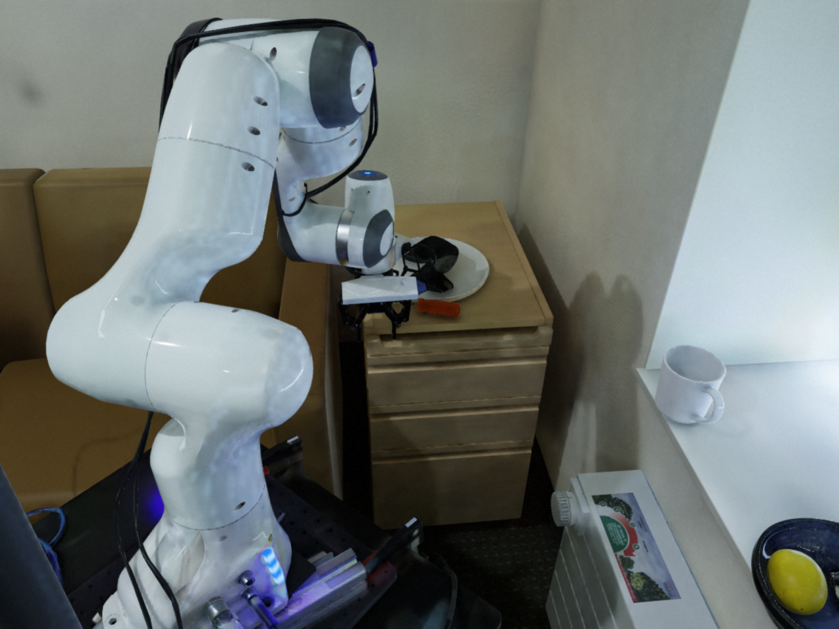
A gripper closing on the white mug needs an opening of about 0.09 m.
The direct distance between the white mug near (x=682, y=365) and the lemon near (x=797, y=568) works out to 0.38 m.
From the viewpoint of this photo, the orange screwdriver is 1.35 m away.
